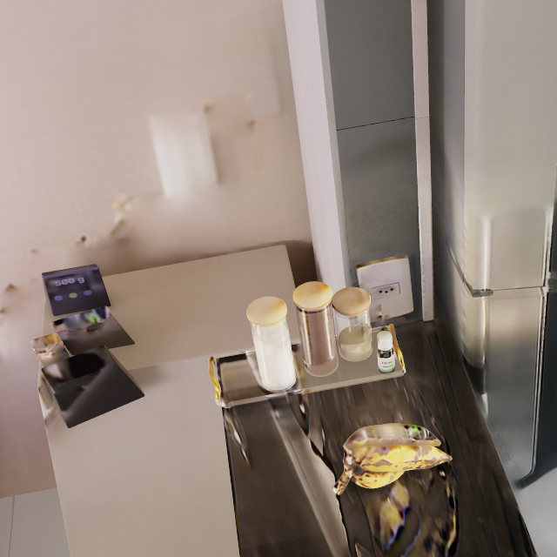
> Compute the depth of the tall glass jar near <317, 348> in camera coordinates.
1.53 meters
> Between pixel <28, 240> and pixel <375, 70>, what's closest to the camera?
pixel <375, 70>
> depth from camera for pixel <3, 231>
2.25 meters
